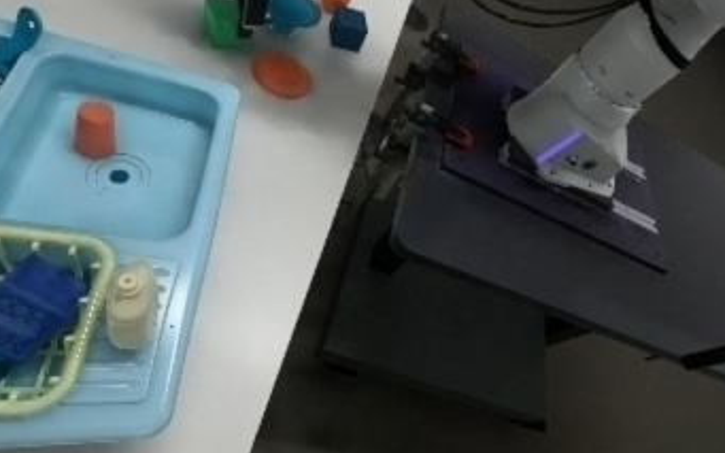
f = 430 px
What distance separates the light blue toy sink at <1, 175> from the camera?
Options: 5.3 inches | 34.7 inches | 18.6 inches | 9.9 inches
18.6 inches
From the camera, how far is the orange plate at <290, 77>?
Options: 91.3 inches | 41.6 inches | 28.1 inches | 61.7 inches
28.1 inches
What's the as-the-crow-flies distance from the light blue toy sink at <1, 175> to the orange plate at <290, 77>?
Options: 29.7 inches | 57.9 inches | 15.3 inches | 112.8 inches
15.3 inches
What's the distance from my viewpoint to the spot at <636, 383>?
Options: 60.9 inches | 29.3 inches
60.9 inches
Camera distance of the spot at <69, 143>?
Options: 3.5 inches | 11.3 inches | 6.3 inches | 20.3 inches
20.3 inches
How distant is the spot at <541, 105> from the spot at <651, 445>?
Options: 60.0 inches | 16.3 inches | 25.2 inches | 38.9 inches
60.0 inches
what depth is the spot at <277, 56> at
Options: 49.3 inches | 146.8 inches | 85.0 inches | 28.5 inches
28.5 inches
